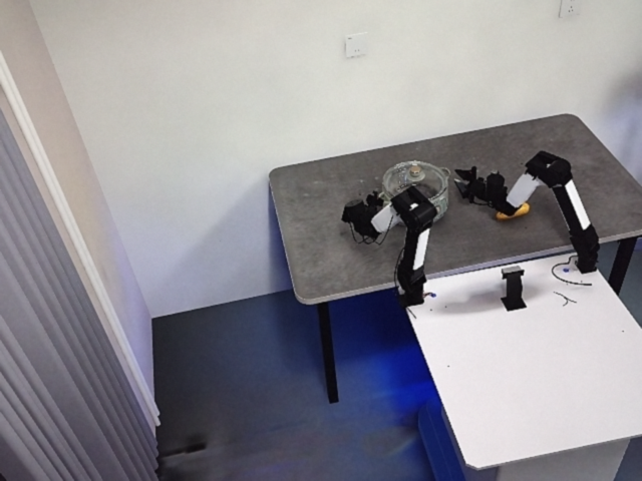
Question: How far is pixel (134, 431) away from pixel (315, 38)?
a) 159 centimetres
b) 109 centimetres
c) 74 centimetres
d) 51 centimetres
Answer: a) 159 centimetres

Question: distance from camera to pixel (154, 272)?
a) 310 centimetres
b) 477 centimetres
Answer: a) 310 centimetres

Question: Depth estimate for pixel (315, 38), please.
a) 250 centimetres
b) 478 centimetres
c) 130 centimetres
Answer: a) 250 centimetres

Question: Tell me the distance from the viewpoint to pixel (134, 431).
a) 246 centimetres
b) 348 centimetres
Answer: a) 246 centimetres

